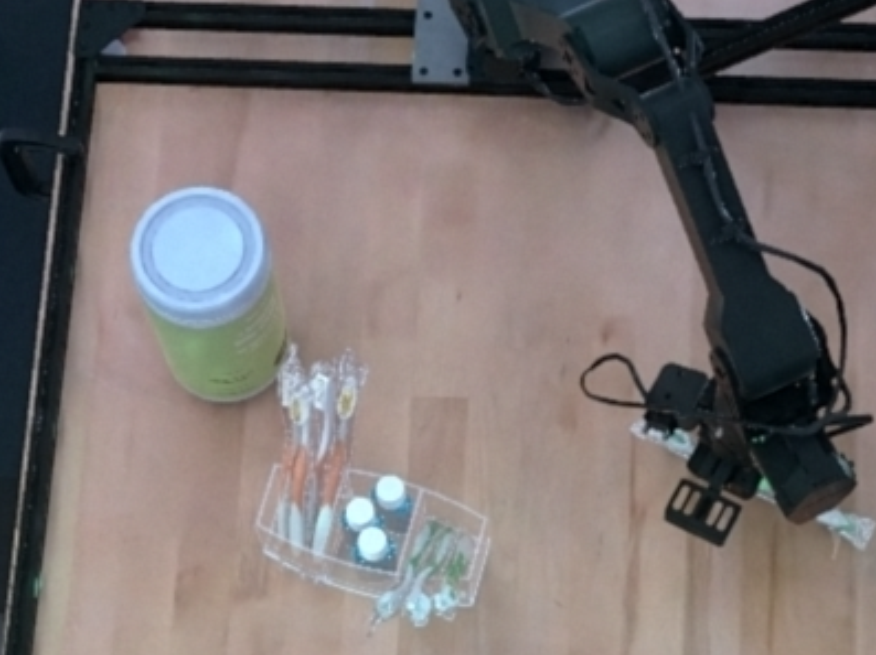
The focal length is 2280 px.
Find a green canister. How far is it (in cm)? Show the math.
Location: (193, 245)
Edge pixels: (150, 315), (275, 273)
Apparent span = √((275 − 150)² + (315 − 273)²) = 132 px
True span ≈ 10.4 cm
Distance = focal length × true span / apparent span = 2280 × 10.4 / 132 = 179.6 cm
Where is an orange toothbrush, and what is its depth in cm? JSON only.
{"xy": [281, 495], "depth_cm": 184.0}
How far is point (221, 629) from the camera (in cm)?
188.2
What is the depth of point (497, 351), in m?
1.95
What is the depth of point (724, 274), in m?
1.62
